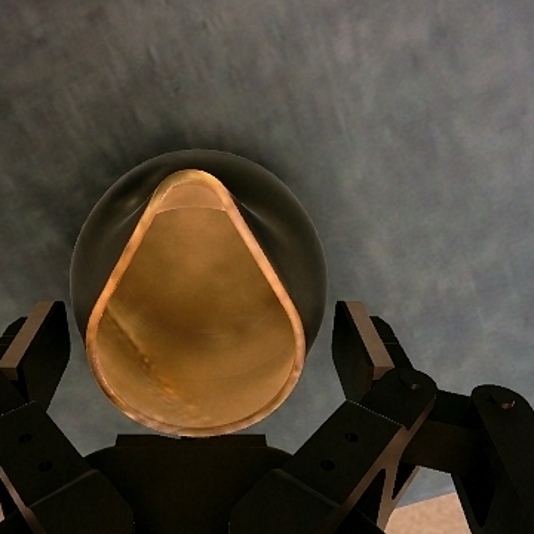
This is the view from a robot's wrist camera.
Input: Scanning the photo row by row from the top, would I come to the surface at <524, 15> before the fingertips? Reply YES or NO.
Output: YES
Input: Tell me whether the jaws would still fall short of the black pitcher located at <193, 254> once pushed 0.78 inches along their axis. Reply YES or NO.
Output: YES
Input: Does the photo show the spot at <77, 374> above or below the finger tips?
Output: below
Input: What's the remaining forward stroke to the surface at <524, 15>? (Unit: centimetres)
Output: 4.2 centimetres
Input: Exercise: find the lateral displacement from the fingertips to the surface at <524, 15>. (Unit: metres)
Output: 0.107 metres to the right
